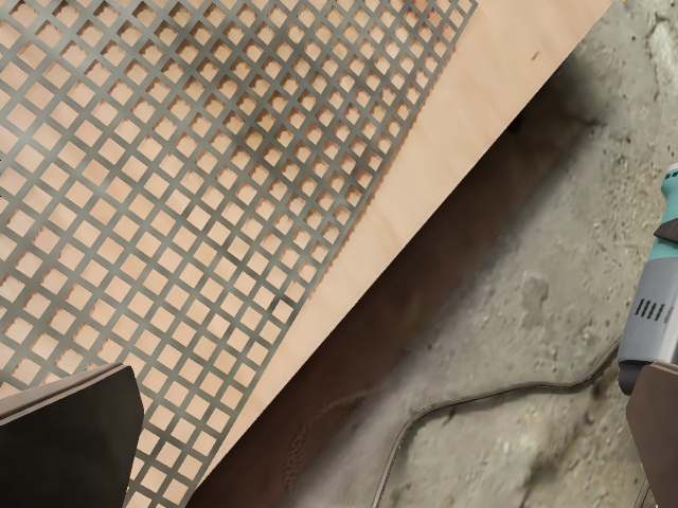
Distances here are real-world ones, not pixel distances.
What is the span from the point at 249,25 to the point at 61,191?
5.45 inches

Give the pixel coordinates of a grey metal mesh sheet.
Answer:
(101,160)

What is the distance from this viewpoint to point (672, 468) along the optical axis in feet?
0.320

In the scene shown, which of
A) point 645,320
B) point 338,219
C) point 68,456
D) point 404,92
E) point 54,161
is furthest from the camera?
point 645,320

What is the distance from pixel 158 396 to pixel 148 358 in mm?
20

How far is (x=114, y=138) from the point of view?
1.212ft

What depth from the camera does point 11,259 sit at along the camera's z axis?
0.341m

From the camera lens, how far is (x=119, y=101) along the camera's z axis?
1.221 ft

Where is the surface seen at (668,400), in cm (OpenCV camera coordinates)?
(4.3, 1.9, 9.8)

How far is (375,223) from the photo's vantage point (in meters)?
0.451

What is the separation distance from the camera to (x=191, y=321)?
15.19 inches

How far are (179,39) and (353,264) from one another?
0.516ft

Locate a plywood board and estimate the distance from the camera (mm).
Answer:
(538, 43), 534 mm

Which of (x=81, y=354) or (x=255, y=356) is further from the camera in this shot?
(x=255, y=356)

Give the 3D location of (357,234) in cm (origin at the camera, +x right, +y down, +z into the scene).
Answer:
(1.1, -1.2, 44.4)

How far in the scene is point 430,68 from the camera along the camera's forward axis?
480 millimetres

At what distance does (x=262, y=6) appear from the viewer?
41.7 centimetres

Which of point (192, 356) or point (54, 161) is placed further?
point (192, 356)
